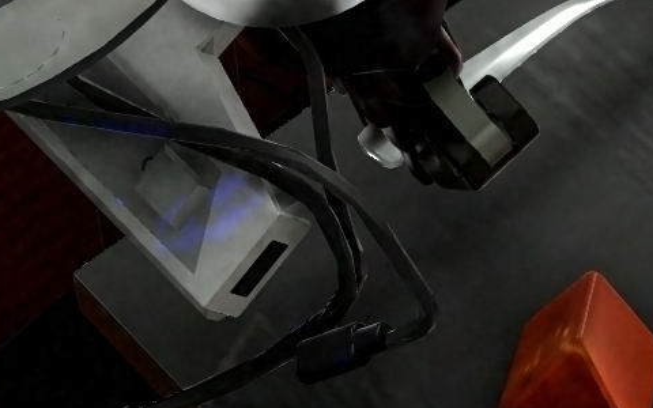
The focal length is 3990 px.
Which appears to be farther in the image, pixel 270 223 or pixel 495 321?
pixel 495 321

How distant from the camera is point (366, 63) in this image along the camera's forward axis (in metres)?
1.135

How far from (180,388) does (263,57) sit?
0.548ft

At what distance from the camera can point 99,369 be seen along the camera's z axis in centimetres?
207.5

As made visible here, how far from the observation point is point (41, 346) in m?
2.084

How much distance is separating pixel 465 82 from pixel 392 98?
0.096 m

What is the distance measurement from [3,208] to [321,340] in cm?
113.0

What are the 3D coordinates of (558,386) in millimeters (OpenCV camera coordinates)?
(72, 57, 1248)

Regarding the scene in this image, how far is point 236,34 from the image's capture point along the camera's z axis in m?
1.107

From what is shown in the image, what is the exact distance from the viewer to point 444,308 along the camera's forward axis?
1.286 metres

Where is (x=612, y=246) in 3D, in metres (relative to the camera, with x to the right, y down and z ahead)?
(0.093, 0.014, 1.296)

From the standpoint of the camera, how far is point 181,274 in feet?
3.534

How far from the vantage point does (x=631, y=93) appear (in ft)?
4.359

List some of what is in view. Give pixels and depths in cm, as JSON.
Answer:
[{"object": "orange red block", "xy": [566, 374], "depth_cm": 124.4}]

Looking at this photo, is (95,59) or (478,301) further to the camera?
(478,301)

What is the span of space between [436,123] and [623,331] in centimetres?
12.1

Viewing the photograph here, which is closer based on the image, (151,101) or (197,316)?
(151,101)

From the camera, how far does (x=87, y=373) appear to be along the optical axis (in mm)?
2074
